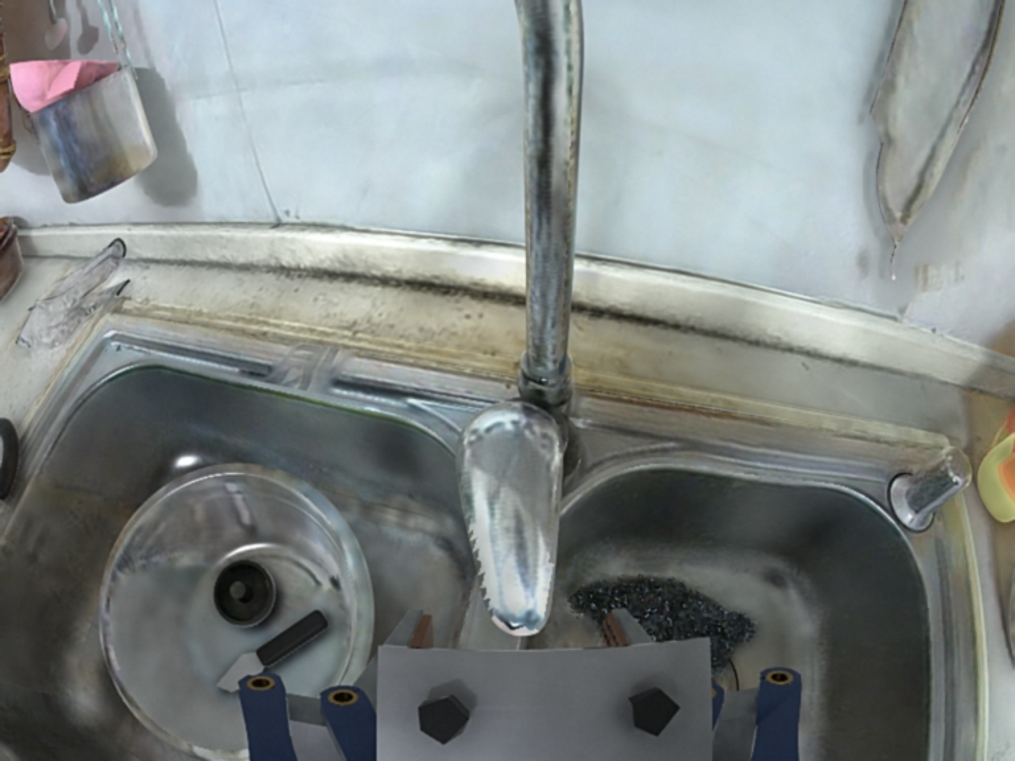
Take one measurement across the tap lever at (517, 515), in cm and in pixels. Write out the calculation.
True span ≈ 4.1 cm
Endpoints: (462, 510), (558, 519)
Apparent span = sqrt((558 - 462)^2 + (519 - 510)^2) = 96 px
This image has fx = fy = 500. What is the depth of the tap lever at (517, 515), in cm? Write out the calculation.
Distance from the camera = focal length * true span / apparent span = 500 * 4.1 / 96 = 21.4 cm
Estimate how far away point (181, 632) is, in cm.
34.2
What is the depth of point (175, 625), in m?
0.340
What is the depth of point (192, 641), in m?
0.344
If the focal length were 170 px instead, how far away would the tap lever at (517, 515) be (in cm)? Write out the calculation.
Distance from the camera = focal length * true span / apparent span = 170 * 4.1 / 96 = 7.3 cm
